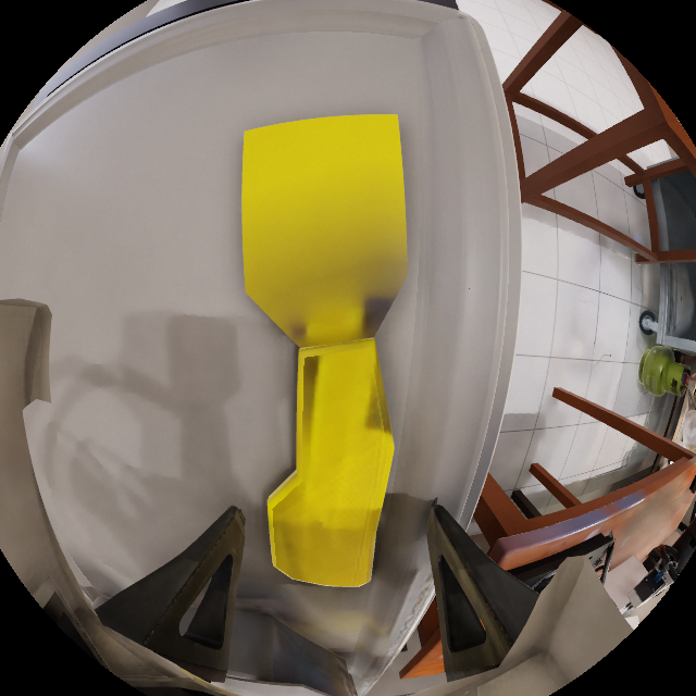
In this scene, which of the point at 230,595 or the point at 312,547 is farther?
the point at 312,547

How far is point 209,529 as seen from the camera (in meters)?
0.073

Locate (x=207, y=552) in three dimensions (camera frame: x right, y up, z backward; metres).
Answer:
(-0.043, -0.063, -0.061)

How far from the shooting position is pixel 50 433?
0.327ft

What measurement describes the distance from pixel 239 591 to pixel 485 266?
21.6cm

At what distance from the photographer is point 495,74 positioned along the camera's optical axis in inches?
2.60

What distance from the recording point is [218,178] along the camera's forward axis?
82 mm

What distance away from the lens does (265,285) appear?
0.085 meters

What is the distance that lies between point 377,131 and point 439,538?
0.476 feet

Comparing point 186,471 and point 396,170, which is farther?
point 186,471

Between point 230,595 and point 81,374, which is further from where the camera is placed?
point 81,374

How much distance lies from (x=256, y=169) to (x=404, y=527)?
0.154 m

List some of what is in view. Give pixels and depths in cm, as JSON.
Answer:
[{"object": "yellow spatula", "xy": [355, 265], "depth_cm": 8.4}, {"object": "green gas cylinder", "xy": [660, 372], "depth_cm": 73.0}]

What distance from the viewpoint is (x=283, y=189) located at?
80 mm

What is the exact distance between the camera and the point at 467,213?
78 millimetres

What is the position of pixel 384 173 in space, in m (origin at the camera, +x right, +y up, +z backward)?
(0.012, 0.058, -0.079)

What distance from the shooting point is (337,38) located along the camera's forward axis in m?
0.070

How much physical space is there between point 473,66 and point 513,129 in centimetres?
92.3
